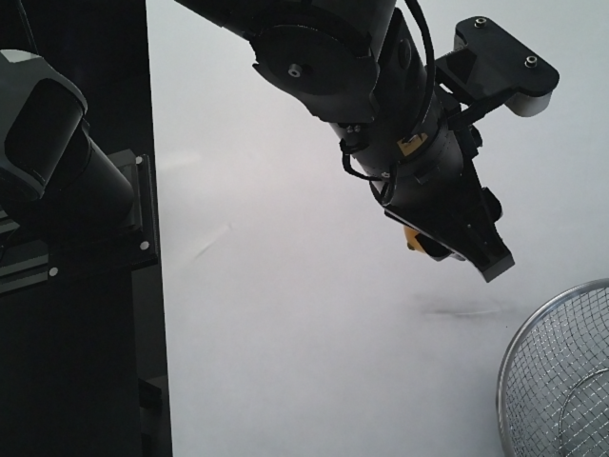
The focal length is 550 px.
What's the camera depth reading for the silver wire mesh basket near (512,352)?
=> about 37.3 centimetres
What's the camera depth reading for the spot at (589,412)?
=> about 41.0 centimetres
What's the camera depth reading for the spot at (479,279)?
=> about 47.2 centimetres
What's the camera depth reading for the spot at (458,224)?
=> about 33.1 centimetres
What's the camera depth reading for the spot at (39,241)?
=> about 152.7 centimetres
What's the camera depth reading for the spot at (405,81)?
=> about 26.1 centimetres
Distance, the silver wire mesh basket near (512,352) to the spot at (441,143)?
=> about 16.2 centimetres
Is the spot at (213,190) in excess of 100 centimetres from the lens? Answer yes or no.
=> no
